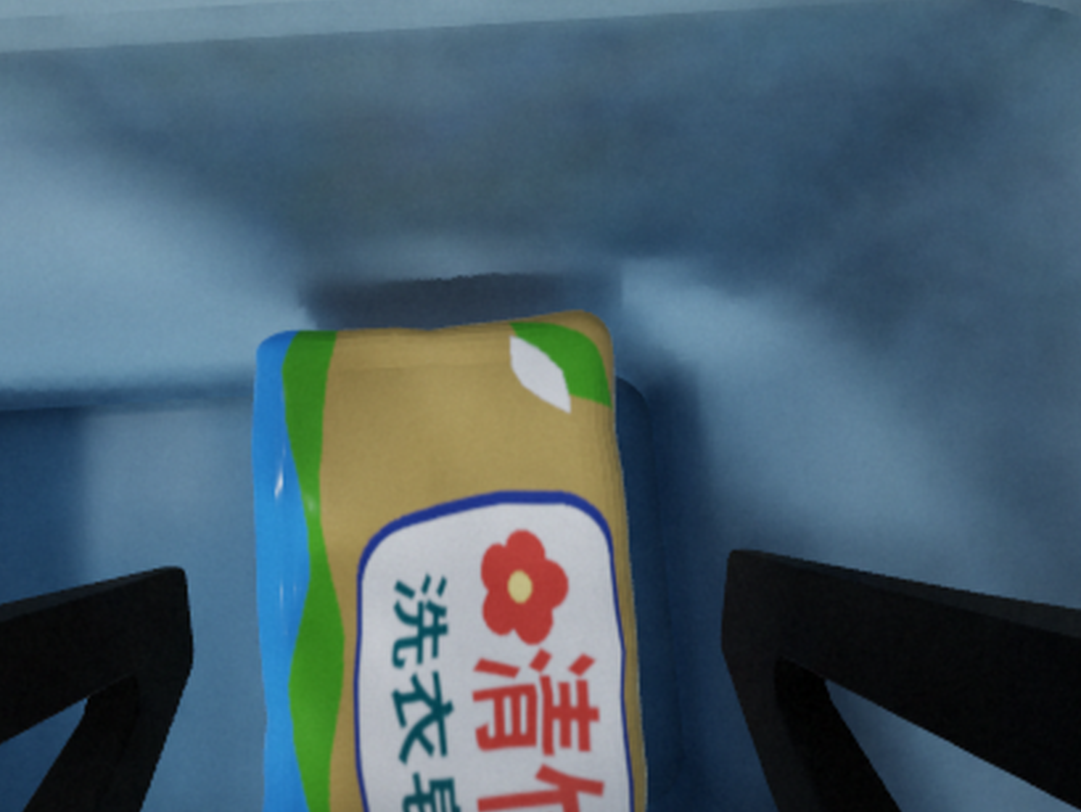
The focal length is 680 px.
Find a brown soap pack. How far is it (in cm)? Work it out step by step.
Pixel: (387, 477)
Endpoints: (257, 603), (634, 595)
Size in pixels = √((634 - 257)² + (603 - 595)²) = 377 px
Real size ≈ 6.2 cm
Depth = focal length × real size / size in pixels = 680 × 6.2 / 377 = 11.2 cm
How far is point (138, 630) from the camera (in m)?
0.076
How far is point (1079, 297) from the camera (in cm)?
8.0
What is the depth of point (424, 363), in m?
0.117
